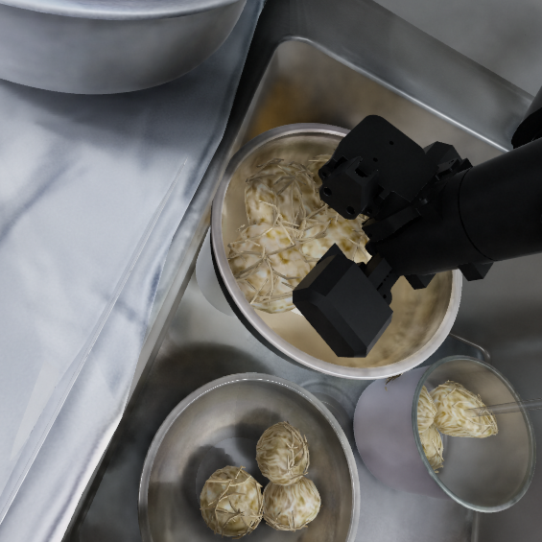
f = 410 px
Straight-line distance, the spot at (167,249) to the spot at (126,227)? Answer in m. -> 0.026 m.
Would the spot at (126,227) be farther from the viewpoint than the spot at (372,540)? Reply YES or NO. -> NO.
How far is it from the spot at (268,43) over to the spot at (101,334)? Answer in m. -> 0.263 m.
